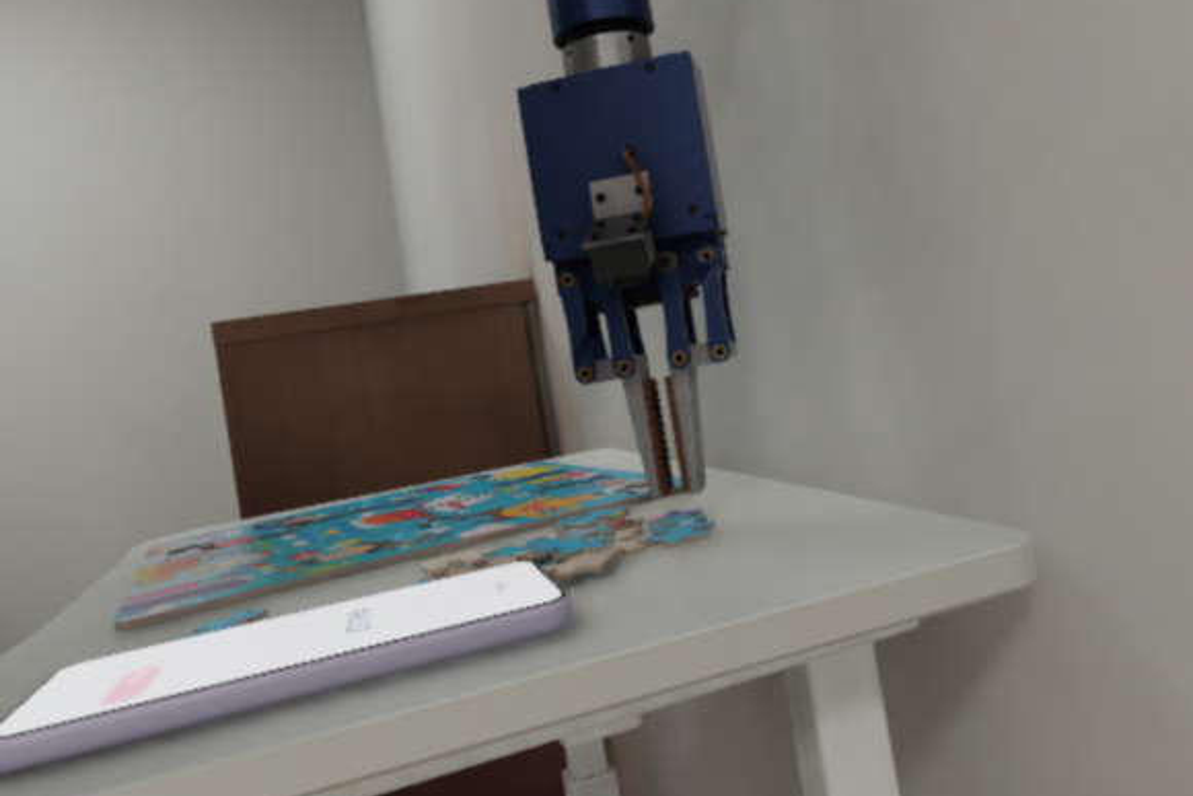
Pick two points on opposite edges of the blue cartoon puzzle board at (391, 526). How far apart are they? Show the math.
Real span ~ 30.2 cm
Opposite edges: (127, 590), (624, 471)
Apparent span = sqrt((624 - 127)**2 + (590 - 471)**2) = 511 px
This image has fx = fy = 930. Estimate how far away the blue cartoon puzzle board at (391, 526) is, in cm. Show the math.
Depth = focal length * real span / apparent span = 930 * 30.2 / 511 = 55.0 cm
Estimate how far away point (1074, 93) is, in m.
0.282
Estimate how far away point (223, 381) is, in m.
1.030
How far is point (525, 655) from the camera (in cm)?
28.5
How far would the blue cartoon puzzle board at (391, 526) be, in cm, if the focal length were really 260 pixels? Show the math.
Depth = focal length * real span / apparent span = 260 * 30.2 / 511 = 15.4 cm
